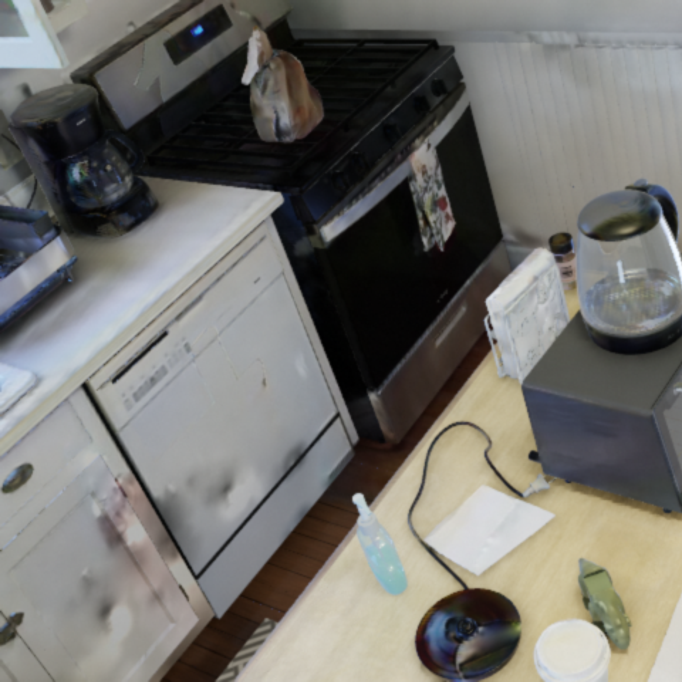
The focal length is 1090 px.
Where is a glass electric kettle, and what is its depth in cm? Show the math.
Position in the image: (635, 250)
Endpoints: (617, 190), (643, 353)
Apparent size = √((643 - 617)² + (353 - 190)²) = 165 px
Physical size ≈ 22.9 cm
Depth = focal length × physical size / apparent size = 1090 × 22.9 / 165 = 151.3 cm
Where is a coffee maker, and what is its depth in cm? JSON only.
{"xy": [51, 122], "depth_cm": 247.6}
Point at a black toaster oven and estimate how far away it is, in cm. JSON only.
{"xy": [671, 426], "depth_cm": 147.1}
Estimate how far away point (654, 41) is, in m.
2.822
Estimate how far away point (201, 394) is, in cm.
256.0
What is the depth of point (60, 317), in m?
2.392
